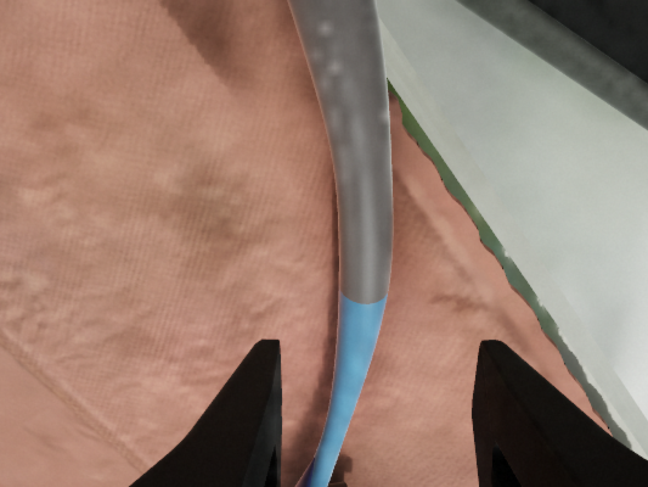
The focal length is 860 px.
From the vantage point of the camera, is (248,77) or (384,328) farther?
(384,328)

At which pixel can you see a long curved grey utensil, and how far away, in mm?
[336, 68], 121 mm

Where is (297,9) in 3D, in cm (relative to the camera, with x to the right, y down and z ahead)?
(-0.4, -3.2, 11.8)

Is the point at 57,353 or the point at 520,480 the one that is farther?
the point at 57,353

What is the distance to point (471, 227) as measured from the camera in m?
0.153

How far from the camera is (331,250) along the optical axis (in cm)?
15.5

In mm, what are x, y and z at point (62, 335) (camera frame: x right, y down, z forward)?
(-51, 18, 166)

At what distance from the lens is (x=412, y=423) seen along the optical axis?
0.587 feet

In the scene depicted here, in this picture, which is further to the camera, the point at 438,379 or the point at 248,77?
the point at 438,379

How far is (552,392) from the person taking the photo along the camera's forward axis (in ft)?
0.326

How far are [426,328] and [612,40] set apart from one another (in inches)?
23.21

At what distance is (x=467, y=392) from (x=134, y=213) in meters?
0.076

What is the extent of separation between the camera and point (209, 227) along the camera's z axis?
0.500 ft

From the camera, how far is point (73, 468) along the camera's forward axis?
0.187 meters

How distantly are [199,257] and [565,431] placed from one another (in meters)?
0.084

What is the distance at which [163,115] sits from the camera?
0.141 m

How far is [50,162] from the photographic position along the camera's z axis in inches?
5.72

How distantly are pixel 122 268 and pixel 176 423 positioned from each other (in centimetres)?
4.0
